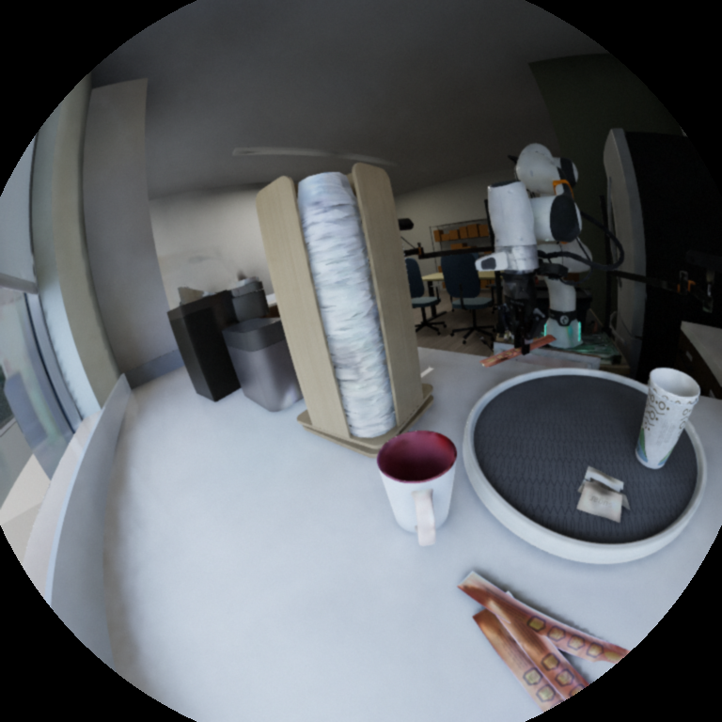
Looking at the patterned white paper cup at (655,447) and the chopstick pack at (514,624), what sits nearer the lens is the chopstick pack.
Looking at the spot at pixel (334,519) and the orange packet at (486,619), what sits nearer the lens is the orange packet at (486,619).
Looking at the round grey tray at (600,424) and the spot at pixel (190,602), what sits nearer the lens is the spot at pixel (190,602).
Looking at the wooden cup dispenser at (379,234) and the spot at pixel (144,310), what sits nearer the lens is the wooden cup dispenser at (379,234).
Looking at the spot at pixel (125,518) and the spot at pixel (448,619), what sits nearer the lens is the spot at pixel (448,619).
